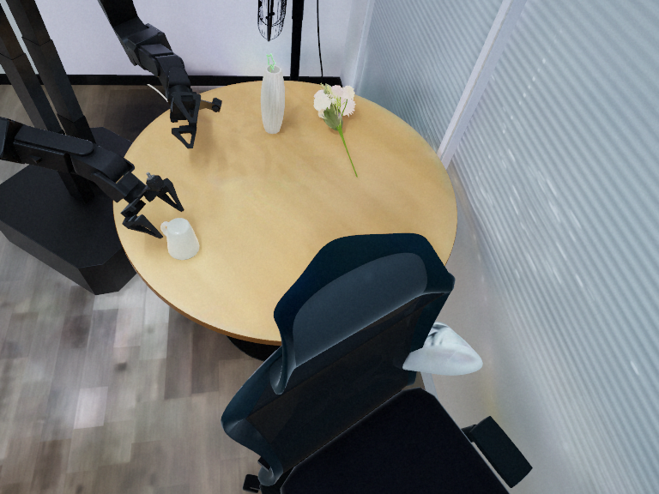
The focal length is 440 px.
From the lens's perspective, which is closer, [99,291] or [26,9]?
[26,9]

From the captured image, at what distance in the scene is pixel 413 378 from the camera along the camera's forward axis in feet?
3.680

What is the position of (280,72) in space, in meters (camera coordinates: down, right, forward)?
(-0.500, -0.141, 1.256)

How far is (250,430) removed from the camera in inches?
32.66

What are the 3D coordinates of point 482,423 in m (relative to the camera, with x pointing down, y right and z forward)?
(0.437, 0.380, 1.088)

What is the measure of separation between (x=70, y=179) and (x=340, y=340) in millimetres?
1434

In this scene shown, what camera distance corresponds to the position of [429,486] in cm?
95.6

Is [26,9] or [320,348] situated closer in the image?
[320,348]

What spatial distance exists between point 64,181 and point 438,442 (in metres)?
1.622

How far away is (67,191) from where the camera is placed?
1.797 metres

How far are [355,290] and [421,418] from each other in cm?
52.1

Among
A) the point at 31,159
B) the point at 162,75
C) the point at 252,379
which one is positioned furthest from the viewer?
the point at 162,75

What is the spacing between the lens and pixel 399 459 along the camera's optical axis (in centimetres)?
98.1

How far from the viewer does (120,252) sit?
168.7cm

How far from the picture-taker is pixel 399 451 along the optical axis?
0.990 m

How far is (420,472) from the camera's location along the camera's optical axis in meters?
0.970

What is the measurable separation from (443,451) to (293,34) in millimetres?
1761
